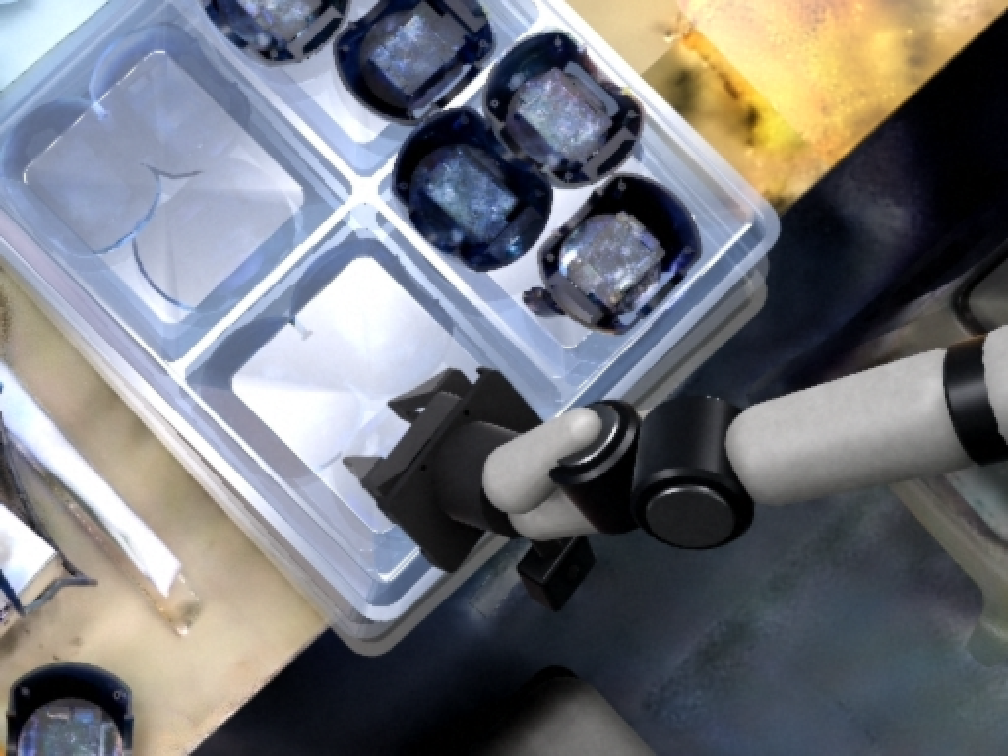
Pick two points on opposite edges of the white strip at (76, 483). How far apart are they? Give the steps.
Real size ≈ 2.5 cm
Edge pixels: (66, 493), (96, 467)
Size in the image = √((96 − 66)² + (493 − 467)²) = 40 px
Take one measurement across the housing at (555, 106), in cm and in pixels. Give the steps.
Real size ≈ 10.4 cm
Edge pixels: (502, 55), (619, 167)
Size in the image = √((619 − 502)² + (167 − 55)²) = 162 px
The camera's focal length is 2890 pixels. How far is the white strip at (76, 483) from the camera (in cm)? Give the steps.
Depth = focal length × real size ÷ size in the image = 2890 × 2.5 ÷ 40 = 180.6 cm
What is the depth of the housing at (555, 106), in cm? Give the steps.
Depth = focal length × real size ÷ size in the image = 2890 × 10.4 ÷ 162 = 185.5 cm
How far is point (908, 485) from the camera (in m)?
2.56
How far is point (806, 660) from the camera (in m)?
2.67
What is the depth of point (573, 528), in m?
1.56
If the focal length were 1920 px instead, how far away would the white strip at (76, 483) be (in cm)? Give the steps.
Depth = focal length × real size ÷ size in the image = 1920 × 2.5 ÷ 40 = 120.0 cm
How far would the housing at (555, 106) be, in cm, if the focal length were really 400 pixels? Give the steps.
Depth = focal length × real size ÷ size in the image = 400 × 10.4 ÷ 162 = 25.7 cm
